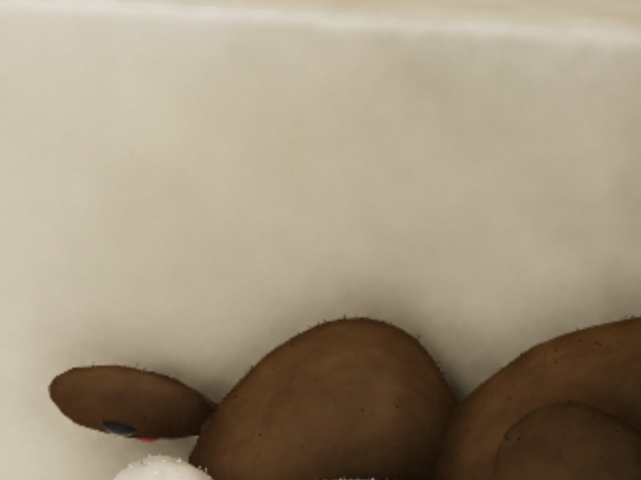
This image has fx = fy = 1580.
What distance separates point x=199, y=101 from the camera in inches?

It's roughly 4.7 inches from the lens.

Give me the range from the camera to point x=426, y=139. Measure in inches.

Approximately 4.7 inches.

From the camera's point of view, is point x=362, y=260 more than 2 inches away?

Yes

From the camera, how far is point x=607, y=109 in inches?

Approximately 4.6 inches.

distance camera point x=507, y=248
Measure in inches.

4.9 inches from the camera.

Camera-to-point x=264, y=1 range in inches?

About 4.6 inches from the camera.

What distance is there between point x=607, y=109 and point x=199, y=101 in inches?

1.2 inches or so.

